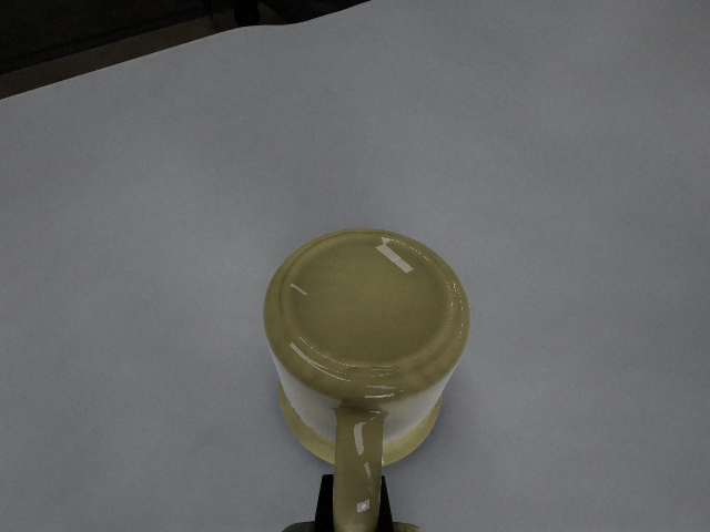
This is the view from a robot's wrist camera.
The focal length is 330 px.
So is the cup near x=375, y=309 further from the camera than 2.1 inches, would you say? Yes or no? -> yes
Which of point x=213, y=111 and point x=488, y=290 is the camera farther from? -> point x=213, y=111
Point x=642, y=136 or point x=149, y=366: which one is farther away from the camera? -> point x=642, y=136
